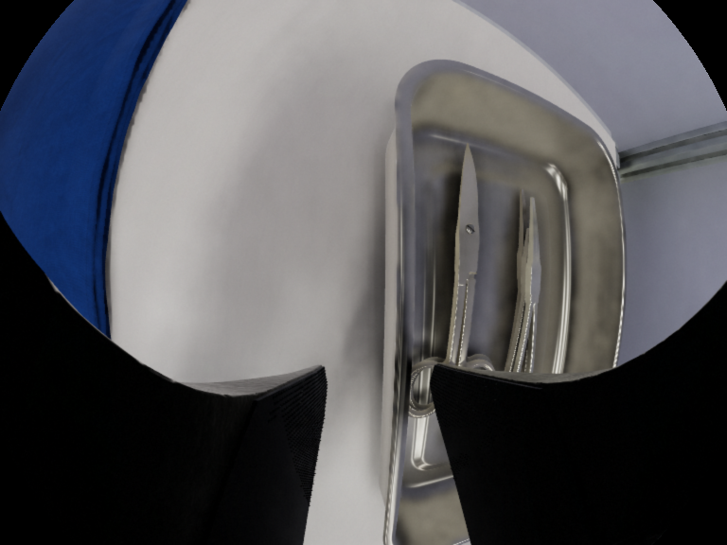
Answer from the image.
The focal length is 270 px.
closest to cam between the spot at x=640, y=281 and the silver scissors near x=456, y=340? The silver scissors near x=456, y=340.
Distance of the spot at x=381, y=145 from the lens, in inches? 5.0 inches.
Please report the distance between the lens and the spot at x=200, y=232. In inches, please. 4.3 inches.
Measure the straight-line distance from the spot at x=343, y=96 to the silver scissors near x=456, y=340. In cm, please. 13.4 centimetres.
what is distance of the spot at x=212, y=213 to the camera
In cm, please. 11.0 centimetres.
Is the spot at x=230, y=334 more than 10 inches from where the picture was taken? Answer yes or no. No.
